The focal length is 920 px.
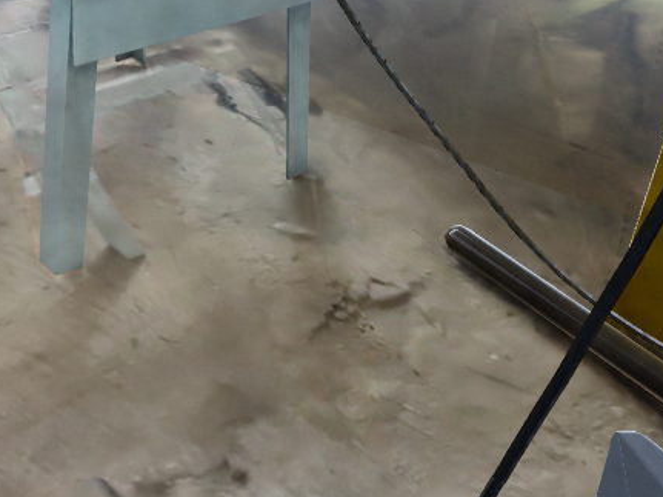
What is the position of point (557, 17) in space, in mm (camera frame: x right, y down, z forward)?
(415, -426, 1688)

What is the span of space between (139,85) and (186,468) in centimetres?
66.1

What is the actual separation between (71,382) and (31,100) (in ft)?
1.68

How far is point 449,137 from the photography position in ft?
4.17

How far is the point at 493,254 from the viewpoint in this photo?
1.01 metres

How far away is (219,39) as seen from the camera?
4.649 ft

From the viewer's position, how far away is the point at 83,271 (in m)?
0.94

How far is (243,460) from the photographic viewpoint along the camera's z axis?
0.78 m

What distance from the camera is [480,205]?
1146mm

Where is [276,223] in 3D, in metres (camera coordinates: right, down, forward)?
(-0.064, -0.029, 1.052)

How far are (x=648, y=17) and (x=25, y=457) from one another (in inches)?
57.34

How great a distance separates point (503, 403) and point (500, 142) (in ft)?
1.64

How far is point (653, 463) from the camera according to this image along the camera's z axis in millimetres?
99

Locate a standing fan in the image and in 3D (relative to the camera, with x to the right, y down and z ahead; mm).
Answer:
(543, 293), at (218, 45, 969)

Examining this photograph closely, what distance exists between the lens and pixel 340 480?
0.78 meters
